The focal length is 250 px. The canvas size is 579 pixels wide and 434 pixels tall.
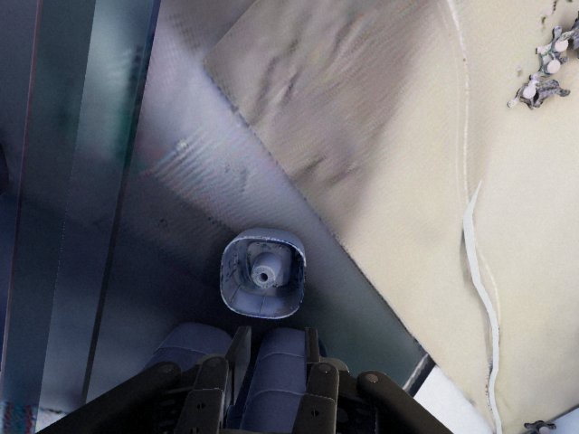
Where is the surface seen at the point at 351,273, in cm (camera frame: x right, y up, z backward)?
(6.9, -6.3, -27.4)

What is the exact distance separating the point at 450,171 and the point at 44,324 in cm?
49.2

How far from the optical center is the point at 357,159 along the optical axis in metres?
0.25

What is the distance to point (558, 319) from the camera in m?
0.26

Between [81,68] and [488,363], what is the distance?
0.52m

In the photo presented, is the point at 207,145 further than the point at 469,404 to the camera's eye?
No

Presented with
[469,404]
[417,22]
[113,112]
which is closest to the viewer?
[417,22]

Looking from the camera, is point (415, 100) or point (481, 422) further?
point (481, 422)

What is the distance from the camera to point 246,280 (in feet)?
0.92

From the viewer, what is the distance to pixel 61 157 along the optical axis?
0.26 meters

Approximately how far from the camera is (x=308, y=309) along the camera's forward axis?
285 mm

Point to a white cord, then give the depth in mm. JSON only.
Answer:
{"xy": [475, 279], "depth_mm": 252}

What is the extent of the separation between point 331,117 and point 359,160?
2.00 inches

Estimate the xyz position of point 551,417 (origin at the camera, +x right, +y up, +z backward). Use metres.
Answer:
(0.295, -0.226, -0.280)

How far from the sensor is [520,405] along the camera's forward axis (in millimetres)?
279

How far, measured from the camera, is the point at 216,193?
266 mm

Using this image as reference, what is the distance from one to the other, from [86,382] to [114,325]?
0.09 metres

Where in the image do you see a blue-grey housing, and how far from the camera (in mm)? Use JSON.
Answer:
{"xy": [247, 265], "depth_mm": 272}

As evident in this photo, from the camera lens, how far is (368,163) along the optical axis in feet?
0.82
